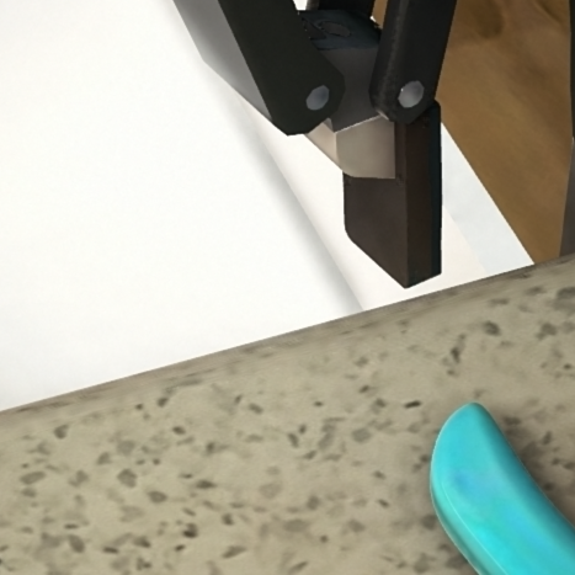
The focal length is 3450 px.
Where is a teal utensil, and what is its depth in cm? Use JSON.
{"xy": [477, 507], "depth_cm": 67.8}
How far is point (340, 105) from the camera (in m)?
0.583
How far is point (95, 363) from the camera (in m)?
0.899
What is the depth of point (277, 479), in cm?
69.9
